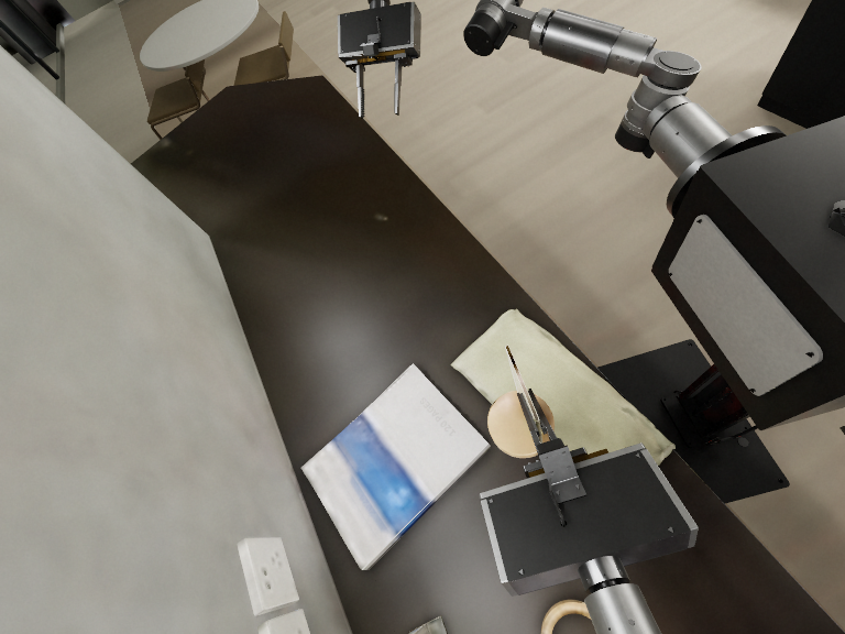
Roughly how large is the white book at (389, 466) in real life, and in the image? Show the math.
Actual size ≈ 29.7 cm
Edge pixels: (332, 521), (453, 407)
Apparent size = √((453 - 332)² + (521 - 407)²) = 166 px
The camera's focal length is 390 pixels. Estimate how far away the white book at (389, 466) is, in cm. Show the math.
Distance from the camera = focal length · actual size / apparent size = 390 · 29.7 / 166 = 69.8 cm
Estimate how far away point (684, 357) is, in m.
1.369
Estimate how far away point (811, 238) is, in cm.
41.2
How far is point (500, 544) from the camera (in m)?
0.343
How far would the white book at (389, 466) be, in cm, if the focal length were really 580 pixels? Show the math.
Distance from the camera = focal length · actual size / apparent size = 580 · 29.7 / 166 = 103.8 cm
